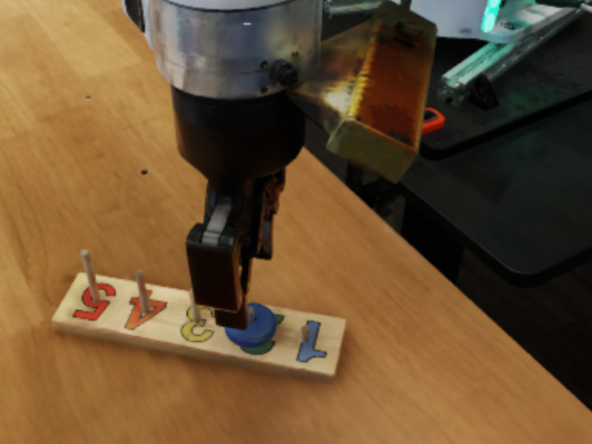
What distance separates the spot at 82,11 from the spot at 190,159? [mm] Just the number.
646

How much farther off is the spot at 449,31 than the spot at 332,199? [mm] Just the number.
131

Check the photo: how much farther is the spot at 421,247 than the spot at 284,275? [mm] Just the number.
457

Is the spot at 82,11 nearer to the camera than the spot at 119,153, or the other way round?
spot at 119,153

What's the z-distance of the spot at 190,159 from the camera? [mm] Just the number.
418

How far from the spot at 421,247 is the spot at 284,275? [mm] Just the number.
491

